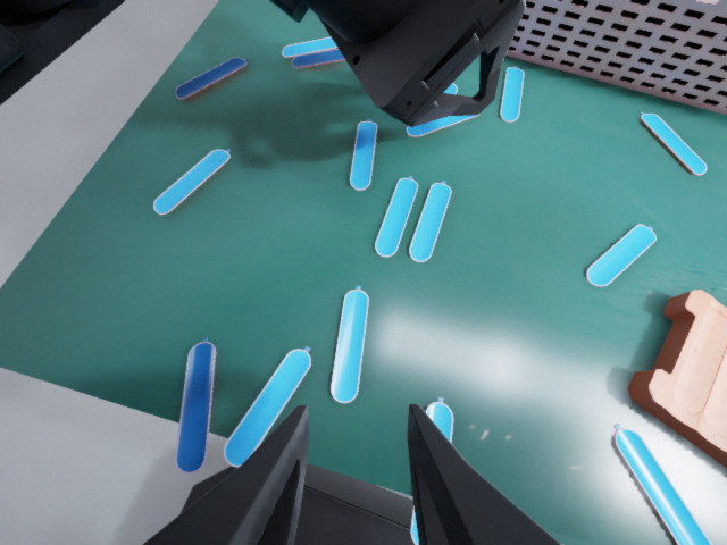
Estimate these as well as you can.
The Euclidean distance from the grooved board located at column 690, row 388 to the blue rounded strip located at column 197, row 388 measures 0.250 meters.
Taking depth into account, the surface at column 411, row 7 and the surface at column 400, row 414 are 0.180 meters apart.
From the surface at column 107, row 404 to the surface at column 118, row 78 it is 1.231 meters.
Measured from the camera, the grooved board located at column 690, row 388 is 0.152 meters away.
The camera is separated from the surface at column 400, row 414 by 0.161 meters.
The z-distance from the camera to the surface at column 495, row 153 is 0.224 meters.
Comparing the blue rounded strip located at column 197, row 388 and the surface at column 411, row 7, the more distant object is the blue rounded strip located at column 197, row 388.
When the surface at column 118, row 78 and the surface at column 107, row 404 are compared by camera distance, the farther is the surface at column 118, row 78.
